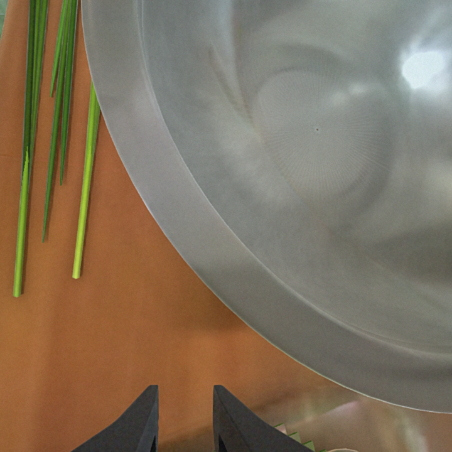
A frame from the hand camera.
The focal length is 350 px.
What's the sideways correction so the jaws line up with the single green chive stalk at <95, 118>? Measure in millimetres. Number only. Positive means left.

+55

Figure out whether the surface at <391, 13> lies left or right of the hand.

right

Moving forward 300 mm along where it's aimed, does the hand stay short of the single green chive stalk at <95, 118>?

no

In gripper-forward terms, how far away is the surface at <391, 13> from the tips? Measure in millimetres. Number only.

213

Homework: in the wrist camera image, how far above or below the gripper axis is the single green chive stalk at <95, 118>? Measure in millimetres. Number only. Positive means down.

-104

